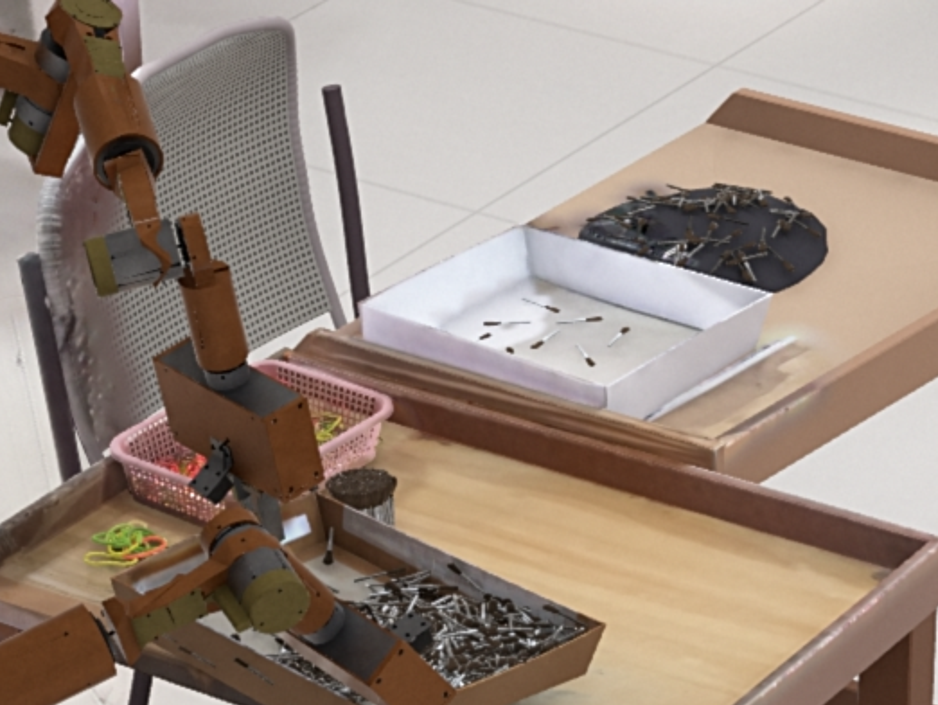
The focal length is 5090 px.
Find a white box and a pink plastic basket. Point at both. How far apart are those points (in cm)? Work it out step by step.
White box: pixel (723, 313), depth ~ 472.1 cm
Pink plastic basket: pixel (385, 410), depth ~ 450.0 cm
Difference in the image plane ~ 32.4 cm
Depth difference = 472.1 - 450.0 = 22.1 cm
Distance = sqrt(difference in the image plane**2 + depth difference**2) = sqrt(32.4**2 + 22.1**2) = 39.2 cm
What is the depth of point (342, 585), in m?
4.219
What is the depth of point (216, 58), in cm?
490.5
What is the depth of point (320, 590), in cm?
382.3
